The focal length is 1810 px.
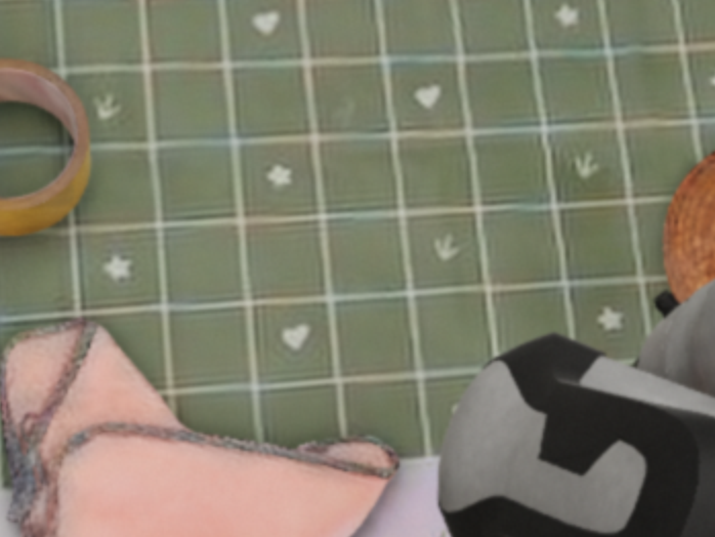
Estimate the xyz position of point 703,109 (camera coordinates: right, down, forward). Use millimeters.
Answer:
(216, -99, 1128)

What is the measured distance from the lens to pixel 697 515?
516 mm

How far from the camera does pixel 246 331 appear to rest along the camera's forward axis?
105.1 centimetres

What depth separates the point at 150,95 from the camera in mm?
1086

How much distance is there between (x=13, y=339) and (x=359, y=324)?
19.8cm

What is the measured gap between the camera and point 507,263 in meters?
1.083

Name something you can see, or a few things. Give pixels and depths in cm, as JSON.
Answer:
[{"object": "yellow tape roll", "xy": [31, 85], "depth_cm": 104.7}, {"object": "pink cloth", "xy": [183, 499], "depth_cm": 100.3}]

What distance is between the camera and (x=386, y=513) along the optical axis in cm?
103.0

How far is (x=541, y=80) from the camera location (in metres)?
1.120

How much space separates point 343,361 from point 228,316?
71 mm

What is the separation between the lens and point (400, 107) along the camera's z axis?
110.4 centimetres

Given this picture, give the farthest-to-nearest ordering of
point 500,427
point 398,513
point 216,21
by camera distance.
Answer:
point 216,21 → point 398,513 → point 500,427

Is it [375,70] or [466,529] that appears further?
[375,70]

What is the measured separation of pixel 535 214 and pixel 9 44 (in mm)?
331

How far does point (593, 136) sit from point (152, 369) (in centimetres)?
30.7

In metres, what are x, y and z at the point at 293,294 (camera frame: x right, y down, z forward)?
(-0.037, 0.015, 1.061)

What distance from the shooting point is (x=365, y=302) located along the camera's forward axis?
1.065m
